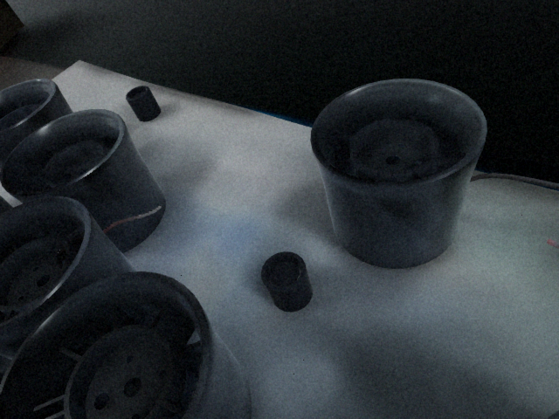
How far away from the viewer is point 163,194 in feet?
0.674

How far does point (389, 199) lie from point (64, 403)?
107 millimetres

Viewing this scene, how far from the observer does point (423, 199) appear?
114 millimetres

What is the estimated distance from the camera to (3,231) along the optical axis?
0.478ft

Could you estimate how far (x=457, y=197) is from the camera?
4.83 inches

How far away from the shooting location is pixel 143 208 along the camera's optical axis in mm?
181

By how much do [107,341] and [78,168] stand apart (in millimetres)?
103

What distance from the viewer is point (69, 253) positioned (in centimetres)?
13.5

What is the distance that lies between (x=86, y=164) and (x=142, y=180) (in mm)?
30

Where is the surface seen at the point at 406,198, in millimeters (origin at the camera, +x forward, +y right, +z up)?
(113, 38, 3)

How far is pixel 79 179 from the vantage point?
14.9 cm

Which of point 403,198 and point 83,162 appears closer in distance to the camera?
point 403,198

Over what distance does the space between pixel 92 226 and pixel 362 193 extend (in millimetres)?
93

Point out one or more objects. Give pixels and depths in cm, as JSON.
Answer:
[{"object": "black cylinder", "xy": [282, 280], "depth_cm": 13.9}]

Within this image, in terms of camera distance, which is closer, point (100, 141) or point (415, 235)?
point (415, 235)

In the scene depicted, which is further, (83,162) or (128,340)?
(83,162)

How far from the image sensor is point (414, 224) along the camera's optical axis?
0.409 feet

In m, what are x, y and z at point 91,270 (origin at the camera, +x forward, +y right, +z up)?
(0.126, -0.064, -0.021)
